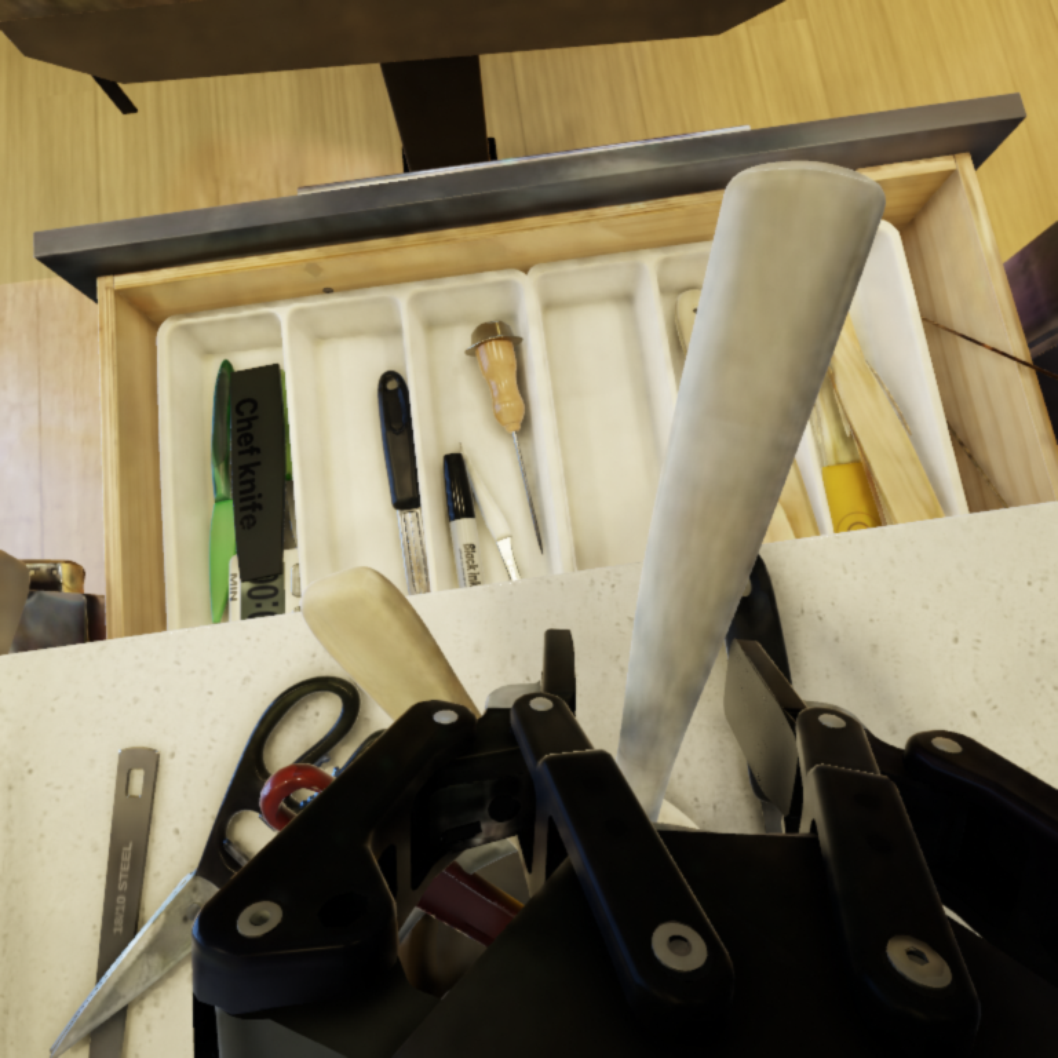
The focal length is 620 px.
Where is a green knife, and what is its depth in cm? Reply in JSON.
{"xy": [219, 566], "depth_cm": 47.5}
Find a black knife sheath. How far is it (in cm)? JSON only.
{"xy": [267, 484], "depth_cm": 47.6}
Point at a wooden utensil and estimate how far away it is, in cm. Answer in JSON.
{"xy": [405, 649], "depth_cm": 14.3}
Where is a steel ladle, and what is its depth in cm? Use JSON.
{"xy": [135, 821], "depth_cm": 30.5}
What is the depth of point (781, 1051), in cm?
6.2
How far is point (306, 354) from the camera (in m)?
0.492
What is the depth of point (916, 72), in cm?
139.4
